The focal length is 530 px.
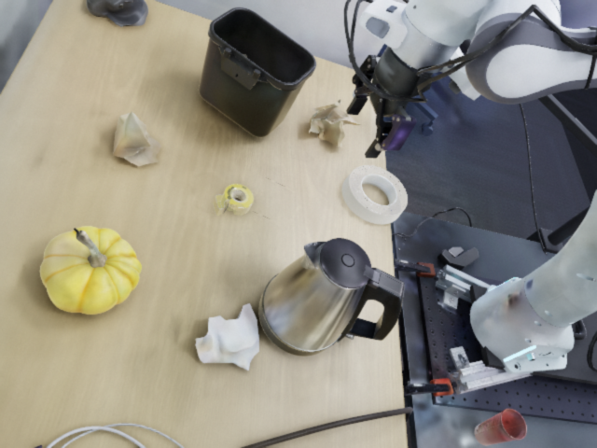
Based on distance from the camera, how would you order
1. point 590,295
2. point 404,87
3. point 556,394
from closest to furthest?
point 404,87 < point 590,295 < point 556,394

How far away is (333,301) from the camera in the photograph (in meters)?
0.722

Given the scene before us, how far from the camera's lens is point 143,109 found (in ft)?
3.252

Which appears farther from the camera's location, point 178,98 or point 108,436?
point 178,98

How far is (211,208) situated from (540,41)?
1.877 ft

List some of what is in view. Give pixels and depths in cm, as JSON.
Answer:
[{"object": "red cup", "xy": [501, 433], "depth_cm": 91.9}, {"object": "yellow pumpkin", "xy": [96, 262], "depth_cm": 72.3}, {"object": "white crumpled tissue", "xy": [238, 340], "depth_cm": 78.5}, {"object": "large tape roll", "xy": [383, 217], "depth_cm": 103.2}, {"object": "crumpled brown paper", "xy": [320, 122], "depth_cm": 112.4}, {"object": "black bin", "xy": [258, 88], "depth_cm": 95.2}]

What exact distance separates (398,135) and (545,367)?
604 mm

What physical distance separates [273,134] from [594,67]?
0.634 metres

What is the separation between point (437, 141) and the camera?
2.673 meters

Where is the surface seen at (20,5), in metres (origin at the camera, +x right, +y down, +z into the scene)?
(-0.619, -0.488, 1.185)

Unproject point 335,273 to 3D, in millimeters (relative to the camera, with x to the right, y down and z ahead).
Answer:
(49, 65, 707)

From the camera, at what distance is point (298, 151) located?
108.1 centimetres

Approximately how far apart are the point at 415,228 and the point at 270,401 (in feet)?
1.968

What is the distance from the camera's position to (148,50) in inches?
42.59

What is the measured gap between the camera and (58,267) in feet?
2.315

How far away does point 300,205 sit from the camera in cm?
100.3

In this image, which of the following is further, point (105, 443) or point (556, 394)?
point (556, 394)

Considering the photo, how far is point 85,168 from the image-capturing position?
34.52 inches
